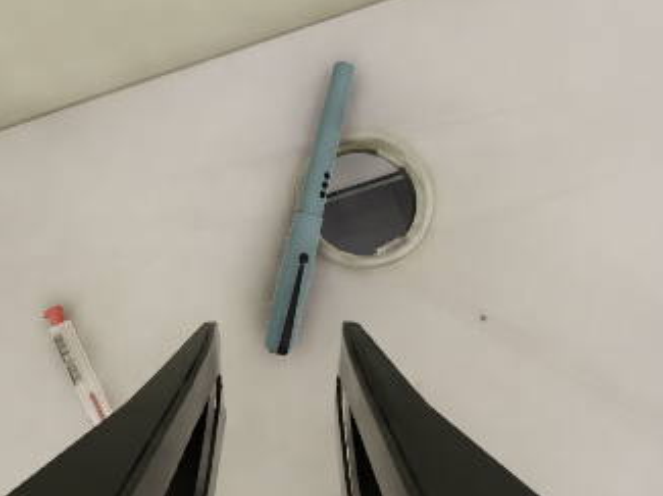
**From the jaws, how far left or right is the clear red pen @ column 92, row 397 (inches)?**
3.5 in to the left

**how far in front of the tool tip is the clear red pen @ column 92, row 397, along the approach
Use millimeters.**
About 59 mm

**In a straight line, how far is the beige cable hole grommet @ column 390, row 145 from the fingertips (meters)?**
About 0.132 m

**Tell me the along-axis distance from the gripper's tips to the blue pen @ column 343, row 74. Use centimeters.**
About 13.0 cm

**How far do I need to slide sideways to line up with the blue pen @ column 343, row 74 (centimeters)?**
3.1 cm to the right

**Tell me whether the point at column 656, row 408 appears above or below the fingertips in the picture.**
Below

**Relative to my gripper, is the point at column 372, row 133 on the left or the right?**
Right

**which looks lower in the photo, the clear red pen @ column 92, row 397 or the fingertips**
The clear red pen @ column 92, row 397

